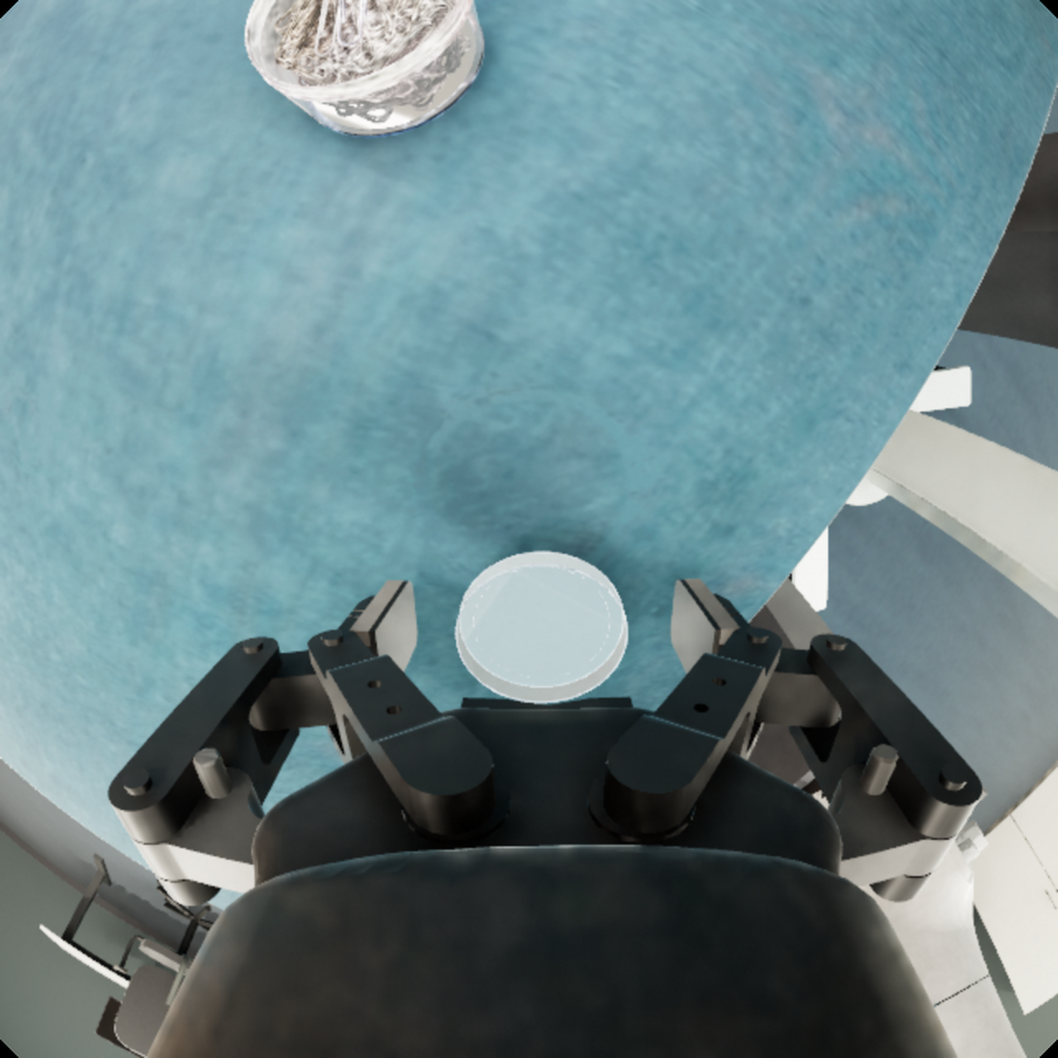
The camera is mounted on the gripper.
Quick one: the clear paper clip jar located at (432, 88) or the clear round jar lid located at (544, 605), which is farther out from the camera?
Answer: The clear round jar lid
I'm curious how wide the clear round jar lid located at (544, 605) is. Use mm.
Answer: 63 millimetres
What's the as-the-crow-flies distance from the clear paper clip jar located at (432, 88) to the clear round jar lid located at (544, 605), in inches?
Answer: 6.6 inches
